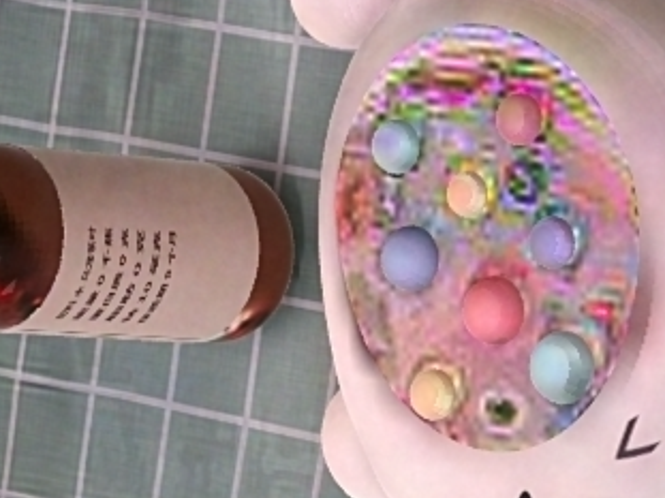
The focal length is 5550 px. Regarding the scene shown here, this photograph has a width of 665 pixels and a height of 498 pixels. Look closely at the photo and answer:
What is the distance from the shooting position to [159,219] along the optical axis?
6.373ft

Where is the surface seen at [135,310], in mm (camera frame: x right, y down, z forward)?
(-69, 22, 1946)

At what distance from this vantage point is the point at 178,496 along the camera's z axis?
2.036m

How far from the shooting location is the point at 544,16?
6.108 ft

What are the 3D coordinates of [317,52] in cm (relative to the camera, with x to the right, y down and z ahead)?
(-0.5, -7.1, 200.2)

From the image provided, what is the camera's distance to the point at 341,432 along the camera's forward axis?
1.931 metres

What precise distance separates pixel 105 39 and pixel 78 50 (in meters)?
0.015

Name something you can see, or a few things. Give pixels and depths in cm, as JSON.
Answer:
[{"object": "white toy", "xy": [657, 272], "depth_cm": 183.3}, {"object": "brown tea bottle", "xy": [33, 221], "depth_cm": 189.7}]

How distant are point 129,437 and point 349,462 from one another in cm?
14.9

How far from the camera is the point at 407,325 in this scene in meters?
1.895

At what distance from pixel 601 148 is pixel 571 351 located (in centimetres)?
6.8

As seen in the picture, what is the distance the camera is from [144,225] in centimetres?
193.6

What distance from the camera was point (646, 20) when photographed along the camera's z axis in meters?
1.856

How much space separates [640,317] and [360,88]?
140 millimetres

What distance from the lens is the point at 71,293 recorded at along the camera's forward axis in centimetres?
191.6
